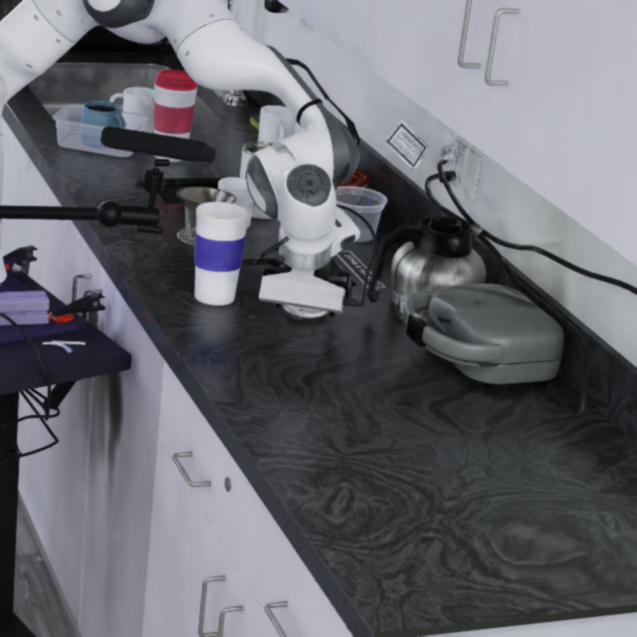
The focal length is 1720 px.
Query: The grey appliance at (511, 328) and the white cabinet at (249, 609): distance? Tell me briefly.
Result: Close to 61 centimetres.
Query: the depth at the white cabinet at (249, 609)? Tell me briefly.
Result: About 248 centimetres.
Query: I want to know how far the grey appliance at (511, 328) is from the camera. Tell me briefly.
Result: Its depth is about 271 centimetres.
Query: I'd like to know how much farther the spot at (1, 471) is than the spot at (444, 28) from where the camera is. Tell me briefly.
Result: I'd say 76 centimetres.
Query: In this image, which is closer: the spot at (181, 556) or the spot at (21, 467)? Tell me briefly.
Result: The spot at (181, 556) sits closer.
